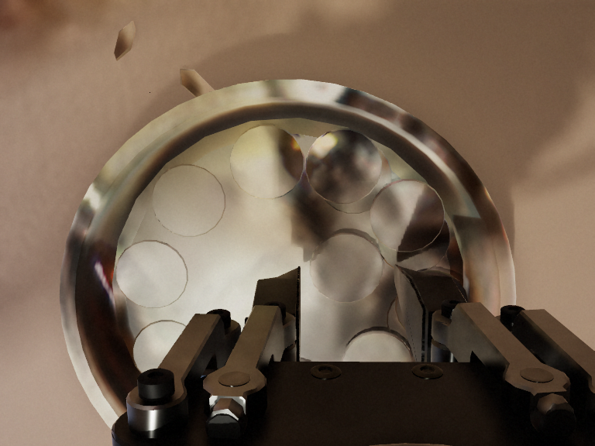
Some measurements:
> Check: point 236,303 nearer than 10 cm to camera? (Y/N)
N
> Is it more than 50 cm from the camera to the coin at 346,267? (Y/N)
N
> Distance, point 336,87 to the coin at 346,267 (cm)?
A string stretched from point 336,87 to the coin at 346,267 would measure 6 cm.
